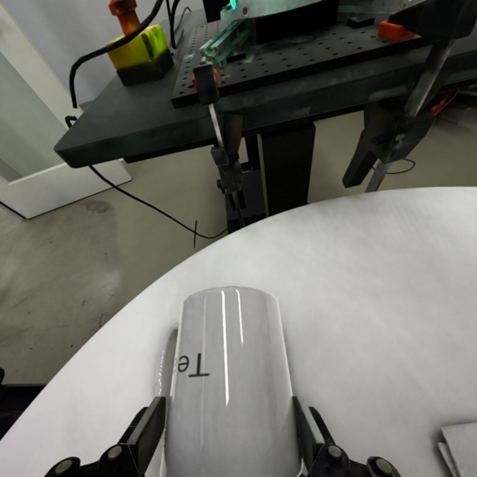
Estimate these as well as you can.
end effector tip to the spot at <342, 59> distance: 0.339 m.
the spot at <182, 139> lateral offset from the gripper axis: Left by 0.058 m.
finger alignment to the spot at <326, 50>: Right by 0.108 m / up by 0.344 m.
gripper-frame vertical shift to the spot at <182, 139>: Up by 0.240 m.
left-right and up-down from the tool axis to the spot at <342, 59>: Right by 0.118 m / up by 0.316 m.
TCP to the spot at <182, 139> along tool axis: 0.057 m.
